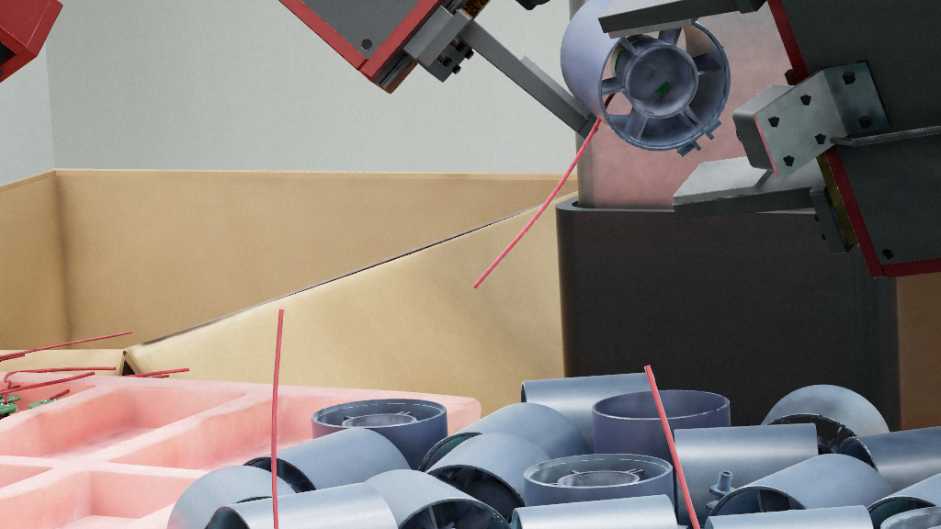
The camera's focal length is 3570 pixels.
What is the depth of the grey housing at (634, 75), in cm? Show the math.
True size: about 7.1 cm
Edges: (560, 57), (727, 99)
Size in the image = sqrt((727 - 560)^2 + (99 - 57)^2) = 172 px
Distance from the camera = focal length * true size / size in the image = 3570 * 7.1 / 172 = 147.4 cm
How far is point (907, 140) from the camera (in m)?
1.279
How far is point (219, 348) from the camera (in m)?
1.728
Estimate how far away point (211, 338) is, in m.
1.729
